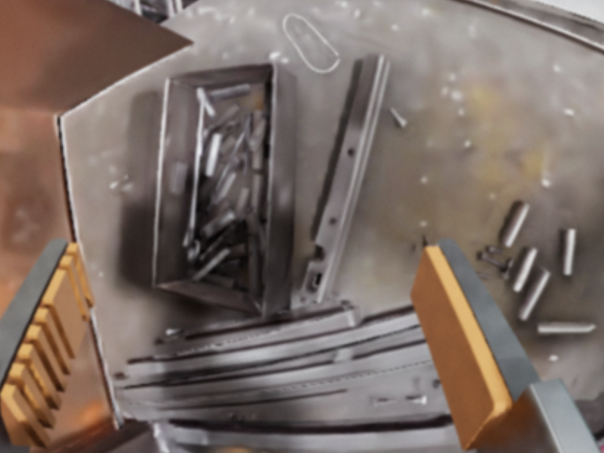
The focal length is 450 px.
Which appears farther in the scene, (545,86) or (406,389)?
(406,389)

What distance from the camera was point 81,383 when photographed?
0.38m

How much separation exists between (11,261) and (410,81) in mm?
365

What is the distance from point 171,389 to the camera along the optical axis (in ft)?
1.26

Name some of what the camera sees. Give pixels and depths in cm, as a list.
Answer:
- grey tool tray (281, 150): 31.4 cm

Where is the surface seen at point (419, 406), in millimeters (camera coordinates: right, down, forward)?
(88, 131, 304)

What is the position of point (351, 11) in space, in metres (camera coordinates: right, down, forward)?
(0.042, -0.165, 0.316)

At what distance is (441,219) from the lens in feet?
0.99

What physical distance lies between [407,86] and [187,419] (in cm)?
34.9

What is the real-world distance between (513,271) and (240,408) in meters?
0.24

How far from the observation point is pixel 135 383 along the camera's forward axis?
0.41m

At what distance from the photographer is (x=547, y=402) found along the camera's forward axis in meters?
0.05

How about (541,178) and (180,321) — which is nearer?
(541,178)

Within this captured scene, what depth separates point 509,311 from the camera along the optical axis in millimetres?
284

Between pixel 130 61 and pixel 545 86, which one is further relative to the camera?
pixel 130 61

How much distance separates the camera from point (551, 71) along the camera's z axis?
264mm

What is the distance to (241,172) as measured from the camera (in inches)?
13.75

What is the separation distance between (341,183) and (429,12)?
0.14m
